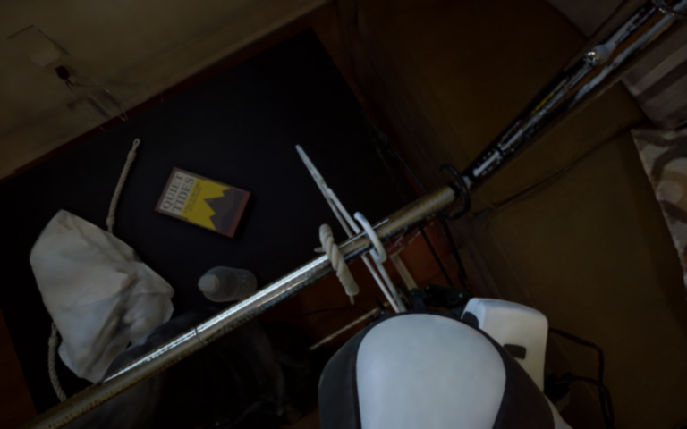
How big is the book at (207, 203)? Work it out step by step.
Real span ≈ 19.0 cm
Edge pixels: (164, 188), (244, 216)
Span in pixels = √((244 - 164)² + (216 - 188)²) = 85 px
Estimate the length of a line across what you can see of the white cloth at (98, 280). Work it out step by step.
Real span ≈ 21.3 cm
Edge pixels: (55, 323), (131, 248)
Span in pixels = √((131 - 55)² + (323 - 248)²) = 107 px
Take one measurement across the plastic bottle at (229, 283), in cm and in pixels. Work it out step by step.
Real span ≈ 5.8 cm
Edge pixels: (229, 267), (229, 301)
Span in pixels = 301 - 267 = 34 px
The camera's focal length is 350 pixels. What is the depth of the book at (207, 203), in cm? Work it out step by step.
Distance = focal length × real span / span in pixels = 350 × 19.0 / 85 = 78.2 cm
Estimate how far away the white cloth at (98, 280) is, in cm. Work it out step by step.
Distance = focal length × real span / span in pixels = 350 × 21.3 / 107 = 69.7 cm
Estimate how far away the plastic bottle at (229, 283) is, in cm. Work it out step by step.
Distance = focal length × real span / span in pixels = 350 × 5.8 / 34 = 59.7 cm
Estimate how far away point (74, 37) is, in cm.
100.0
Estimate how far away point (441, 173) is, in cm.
87.6
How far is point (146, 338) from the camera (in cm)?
48.6
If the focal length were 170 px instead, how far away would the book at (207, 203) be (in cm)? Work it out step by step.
Distance = focal length × real span / span in pixels = 170 × 19.0 / 85 = 38.0 cm
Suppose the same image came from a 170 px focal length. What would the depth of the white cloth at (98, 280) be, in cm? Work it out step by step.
Distance = focal length × real span / span in pixels = 170 × 21.3 / 107 = 33.8 cm
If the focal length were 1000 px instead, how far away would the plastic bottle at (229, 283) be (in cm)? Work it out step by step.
Distance = focal length × real span / span in pixels = 1000 × 5.8 / 34 = 170.6 cm
